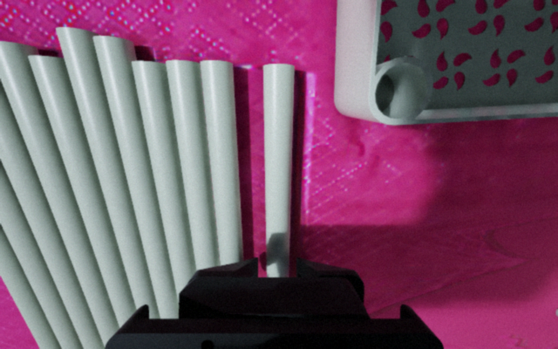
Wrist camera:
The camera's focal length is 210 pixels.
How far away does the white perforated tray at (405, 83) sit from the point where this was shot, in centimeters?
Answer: 9.3
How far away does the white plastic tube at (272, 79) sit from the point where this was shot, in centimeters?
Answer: 11.2
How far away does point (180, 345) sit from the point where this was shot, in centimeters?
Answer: 6.3
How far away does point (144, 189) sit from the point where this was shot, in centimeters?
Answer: 13.3
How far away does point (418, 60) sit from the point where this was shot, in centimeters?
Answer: 7.8
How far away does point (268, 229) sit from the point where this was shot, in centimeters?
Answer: 14.6
